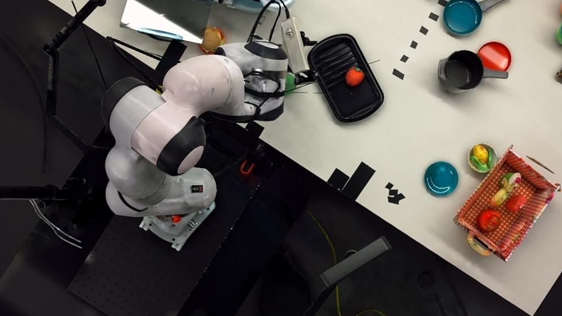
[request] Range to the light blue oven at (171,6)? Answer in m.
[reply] 1.88 m
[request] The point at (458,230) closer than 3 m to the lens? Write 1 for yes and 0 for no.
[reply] 1
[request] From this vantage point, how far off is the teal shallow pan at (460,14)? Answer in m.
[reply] 1.88 m
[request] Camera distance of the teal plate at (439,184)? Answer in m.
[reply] 1.87 m
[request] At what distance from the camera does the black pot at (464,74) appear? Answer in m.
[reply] 1.88 m
